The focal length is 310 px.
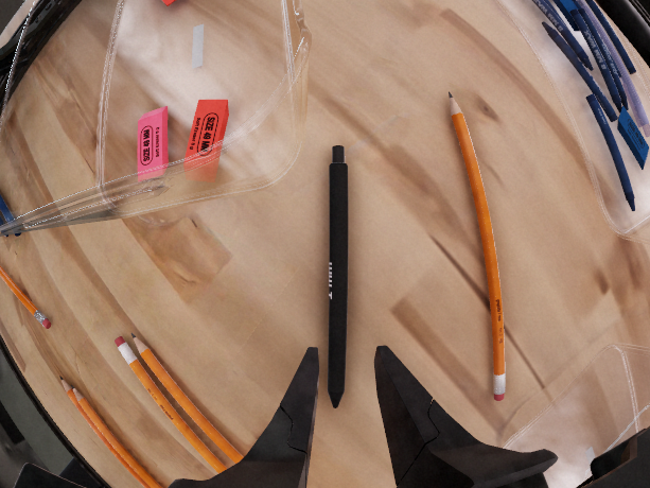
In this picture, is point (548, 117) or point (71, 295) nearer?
point (548, 117)

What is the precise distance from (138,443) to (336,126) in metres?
0.272

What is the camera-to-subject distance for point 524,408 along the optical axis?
0.160m

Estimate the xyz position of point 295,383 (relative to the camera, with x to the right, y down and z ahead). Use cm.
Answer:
(-0.9, 4.6, 9.4)

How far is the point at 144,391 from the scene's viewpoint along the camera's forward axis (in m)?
0.175

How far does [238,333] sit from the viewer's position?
0.170 metres

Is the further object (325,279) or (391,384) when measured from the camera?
(325,279)

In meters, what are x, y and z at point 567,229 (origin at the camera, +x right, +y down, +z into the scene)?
(0.158, -0.012, 0.158)

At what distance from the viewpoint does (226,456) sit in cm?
17.2

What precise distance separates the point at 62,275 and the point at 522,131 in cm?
34.2

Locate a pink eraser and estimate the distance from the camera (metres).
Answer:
(156, 139), 0.160 metres

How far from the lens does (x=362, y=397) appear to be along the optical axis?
0.546 ft

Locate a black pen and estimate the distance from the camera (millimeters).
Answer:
[335,314], 156 millimeters

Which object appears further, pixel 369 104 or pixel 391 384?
pixel 369 104

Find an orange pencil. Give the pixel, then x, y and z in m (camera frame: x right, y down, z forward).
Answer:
[486, 238], at (0.089, -0.004, 0.155)

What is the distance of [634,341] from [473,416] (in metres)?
0.163

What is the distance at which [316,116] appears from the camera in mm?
166

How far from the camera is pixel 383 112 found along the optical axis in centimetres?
16.4

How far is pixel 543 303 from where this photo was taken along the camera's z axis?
15.9cm

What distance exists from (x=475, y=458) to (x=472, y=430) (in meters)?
0.141
